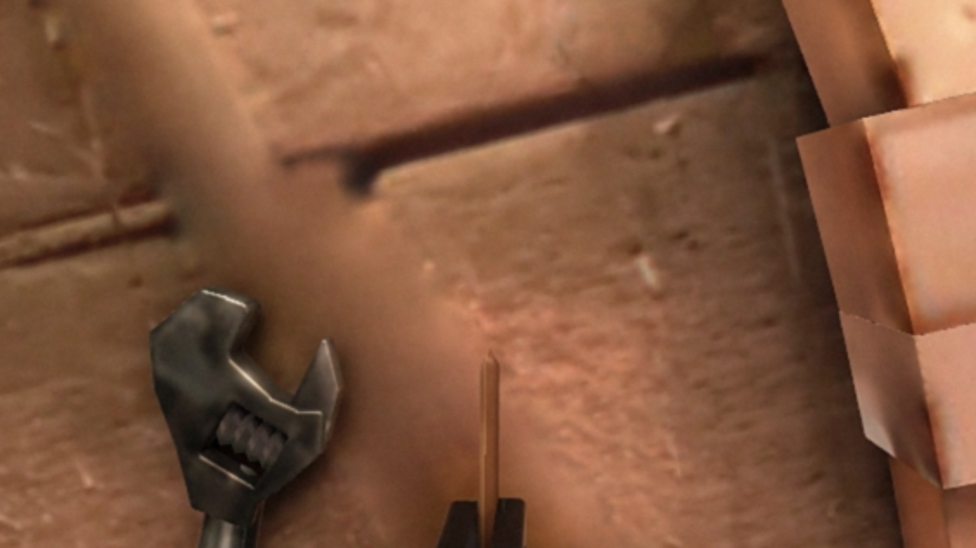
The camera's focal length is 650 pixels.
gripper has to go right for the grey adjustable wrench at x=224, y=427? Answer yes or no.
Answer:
No.
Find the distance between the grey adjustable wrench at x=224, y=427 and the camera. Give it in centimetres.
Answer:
19.3 centimetres.
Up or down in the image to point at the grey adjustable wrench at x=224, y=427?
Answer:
Up.
